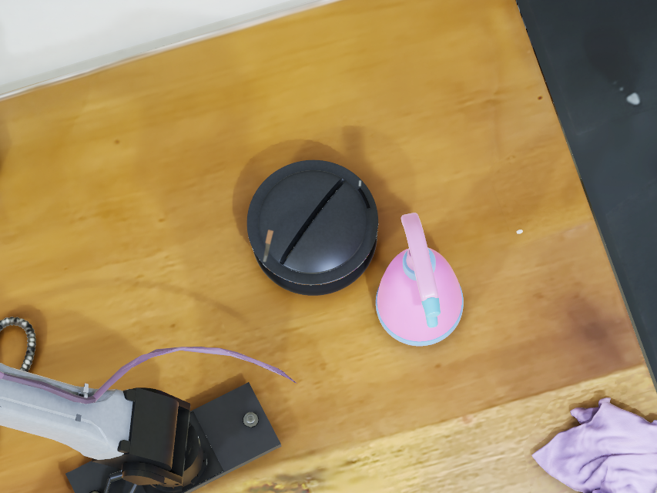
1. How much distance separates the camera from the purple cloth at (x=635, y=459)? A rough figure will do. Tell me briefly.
The purple cloth at (x=635, y=459) sits about 265 cm away.
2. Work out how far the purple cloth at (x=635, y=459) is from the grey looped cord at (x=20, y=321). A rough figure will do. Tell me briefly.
Straight line: 65 cm.
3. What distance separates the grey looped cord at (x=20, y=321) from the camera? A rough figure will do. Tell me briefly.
I'd say 274 cm.
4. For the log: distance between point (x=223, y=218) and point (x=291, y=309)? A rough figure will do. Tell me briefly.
12 cm or so.
